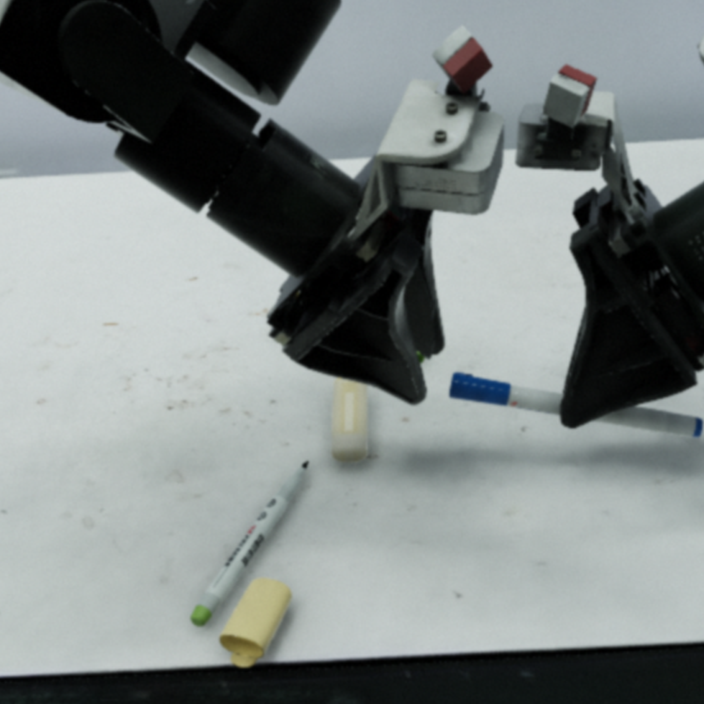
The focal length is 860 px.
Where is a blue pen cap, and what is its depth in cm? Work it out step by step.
Pixel: (465, 389)
Edge pixels: (451, 384), (508, 394)
Span in the image = √((508 − 451)² + (394 − 384)²) = 58 px
Physical span ≈ 3.4 cm
Distance = focal length × physical span / span in the image = 860 × 3.4 / 58 = 50.4 cm
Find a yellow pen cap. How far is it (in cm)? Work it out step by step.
Pixel: (246, 635)
Edge pixels: (233, 662), (274, 579)
Span in the image = √((274 − 233)² + (662 − 579)²) = 93 px
Physical span ≈ 4.6 cm
Distance = focal length × physical span / span in the image = 860 × 4.6 / 93 = 42.5 cm
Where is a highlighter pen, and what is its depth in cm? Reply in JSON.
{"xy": [345, 389], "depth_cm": 58.2}
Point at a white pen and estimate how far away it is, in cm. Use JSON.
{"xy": [212, 601], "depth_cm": 44.2}
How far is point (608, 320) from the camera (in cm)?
45.9
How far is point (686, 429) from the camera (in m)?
0.493
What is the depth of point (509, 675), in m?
0.408
